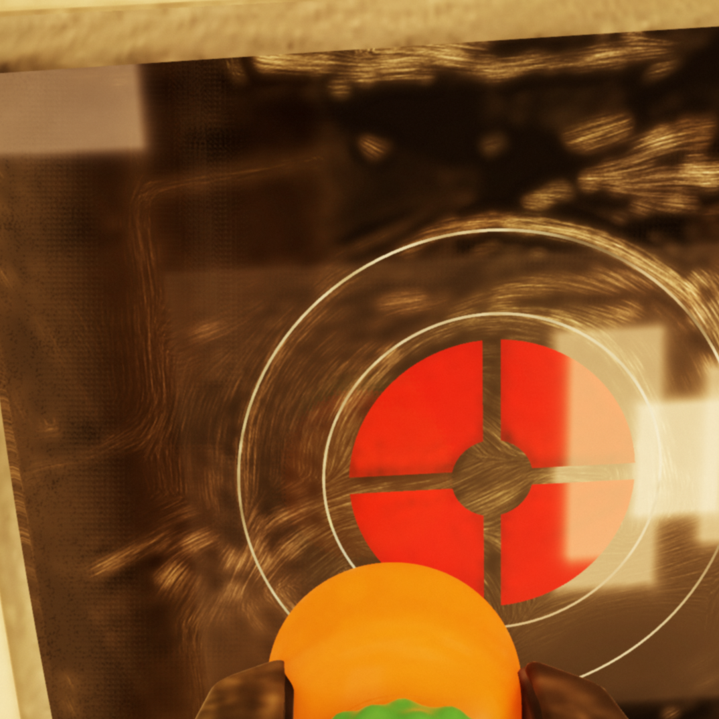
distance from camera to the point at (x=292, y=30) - 15.7 cm
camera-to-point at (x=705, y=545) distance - 18.6 cm
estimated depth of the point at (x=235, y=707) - 12.3 cm
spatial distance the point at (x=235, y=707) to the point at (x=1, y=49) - 10.5 cm
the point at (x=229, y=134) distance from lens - 16.2 cm
